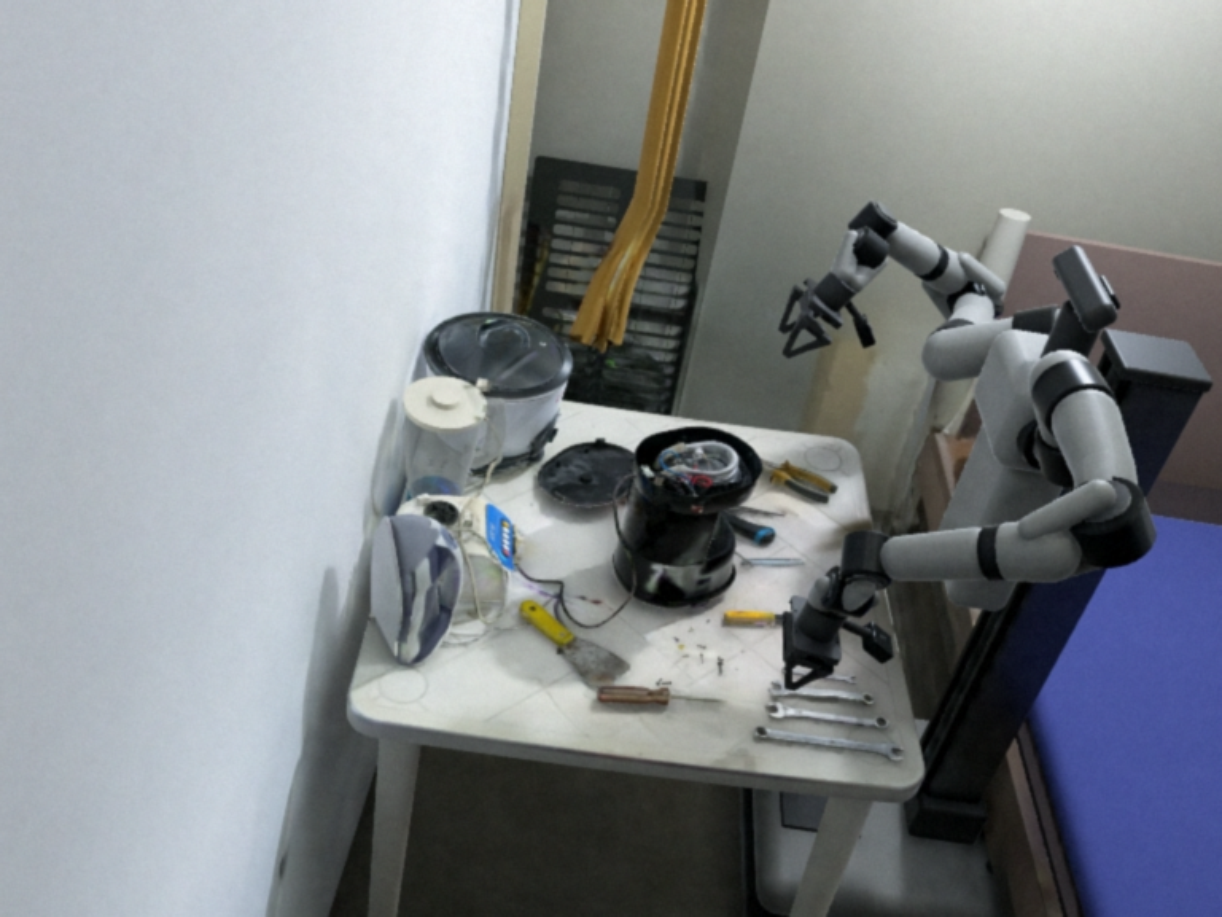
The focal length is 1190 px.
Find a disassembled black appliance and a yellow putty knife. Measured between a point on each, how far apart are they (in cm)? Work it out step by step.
Disassembled black appliance: pixel (692, 492), depth ≈ 174.0 cm
Yellow putty knife: pixel (587, 663), depth ≈ 174.7 cm
Gap across the image ≈ 29.4 cm
Depth gap = 174.7 − 174.0 = 0.7 cm
Distance = √(gap across the image² + depth gap²) = √(29.4² + 0.7²) = 29.4 cm
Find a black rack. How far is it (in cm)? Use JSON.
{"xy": [638, 379], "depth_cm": 325.9}
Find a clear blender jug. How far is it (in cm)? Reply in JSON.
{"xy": [455, 454], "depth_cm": 182.4}
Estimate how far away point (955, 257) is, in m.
2.040
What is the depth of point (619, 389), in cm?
326.5
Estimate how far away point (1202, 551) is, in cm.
263.1
